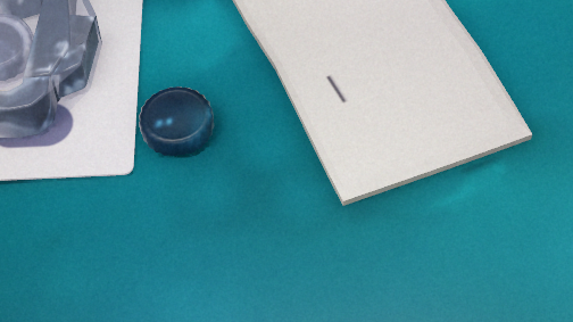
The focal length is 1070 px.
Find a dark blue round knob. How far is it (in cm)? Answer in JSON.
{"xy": [174, 130], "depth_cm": 46.4}
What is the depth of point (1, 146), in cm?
46.5
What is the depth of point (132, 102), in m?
0.482
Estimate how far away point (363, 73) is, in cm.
48.8
